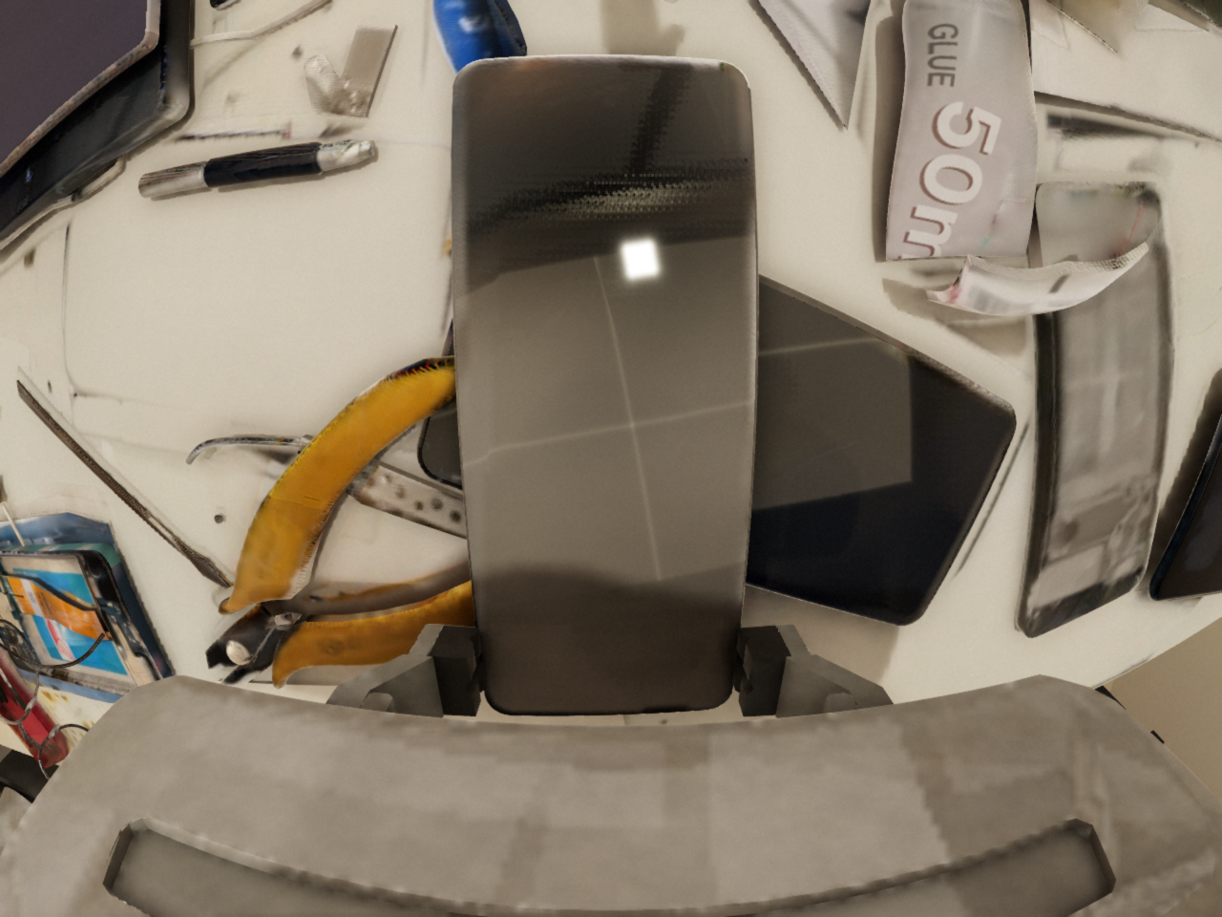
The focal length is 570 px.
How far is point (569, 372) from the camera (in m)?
0.119
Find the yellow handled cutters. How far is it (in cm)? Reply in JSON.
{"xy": [268, 545], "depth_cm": 14.2}
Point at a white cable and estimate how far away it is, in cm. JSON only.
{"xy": [280, 23], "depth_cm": 10.7}
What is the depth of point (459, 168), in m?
0.107
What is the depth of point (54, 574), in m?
0.157
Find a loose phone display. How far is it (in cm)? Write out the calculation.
Location: (620, 441)
Edges: (456, 387), (757, 381)
Span in pixels = √((757 - 456)² + (387 - 381)²) = 301 px
Actual span ≈ 6.5 cm
Depth = focal length × actual span / span in pixels = 570 × 6.5 / 301 = 12.3 cm
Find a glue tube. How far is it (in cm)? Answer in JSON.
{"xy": [961, 82], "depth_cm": 9.2}
